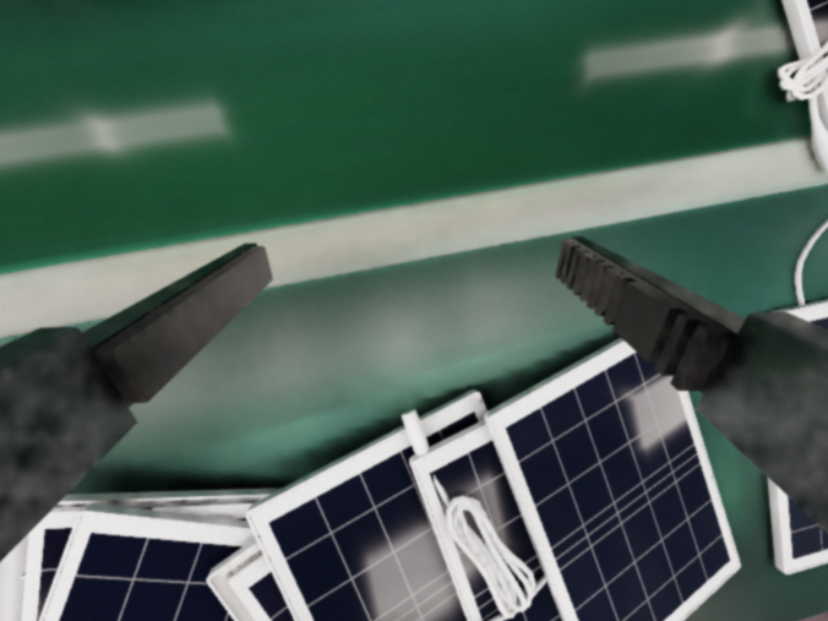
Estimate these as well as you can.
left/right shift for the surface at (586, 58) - Right: 4.9 in.
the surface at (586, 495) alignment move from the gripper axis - Right: 4.6 in / down: 7.1 in.
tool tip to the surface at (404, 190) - 5.3 in.
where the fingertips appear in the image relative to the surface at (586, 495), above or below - Above.
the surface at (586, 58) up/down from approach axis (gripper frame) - Up: 3.4 in.
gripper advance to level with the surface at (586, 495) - 1.2 in.
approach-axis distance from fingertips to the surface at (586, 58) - 7.2 in.
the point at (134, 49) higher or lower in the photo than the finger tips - Higher.
